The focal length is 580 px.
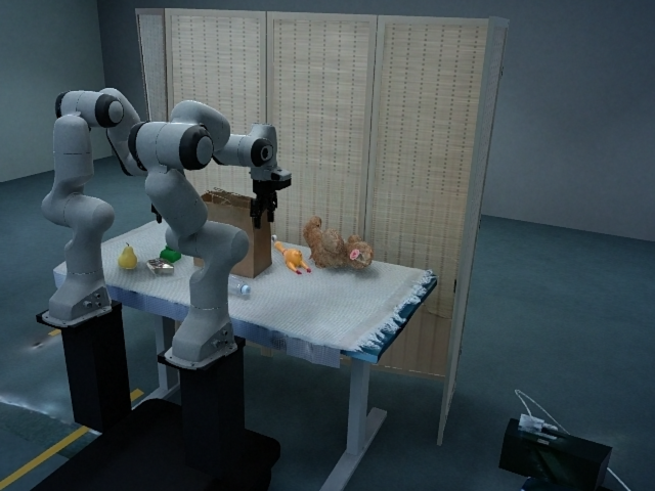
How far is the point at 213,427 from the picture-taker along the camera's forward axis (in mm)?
1772

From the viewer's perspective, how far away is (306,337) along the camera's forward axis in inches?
72.53

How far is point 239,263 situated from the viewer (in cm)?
225.2

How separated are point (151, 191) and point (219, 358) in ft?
1.792

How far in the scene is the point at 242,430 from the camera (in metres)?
1.902

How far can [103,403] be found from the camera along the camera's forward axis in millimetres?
2006

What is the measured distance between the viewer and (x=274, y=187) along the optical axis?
1828 mm

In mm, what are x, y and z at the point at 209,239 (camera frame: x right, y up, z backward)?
(-324, 15, -1576)

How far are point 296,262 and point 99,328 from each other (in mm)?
796

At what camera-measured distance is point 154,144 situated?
1.367 metres

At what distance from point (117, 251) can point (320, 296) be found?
951 mm

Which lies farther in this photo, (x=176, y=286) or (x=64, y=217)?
(x=176, y=286)

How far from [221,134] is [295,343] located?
0.712 m

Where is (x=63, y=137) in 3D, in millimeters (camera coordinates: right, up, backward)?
(-784, 321, -1711)

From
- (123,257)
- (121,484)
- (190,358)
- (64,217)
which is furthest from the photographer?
(123,257)

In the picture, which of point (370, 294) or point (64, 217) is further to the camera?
point (370, 294)

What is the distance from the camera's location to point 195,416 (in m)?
1.792
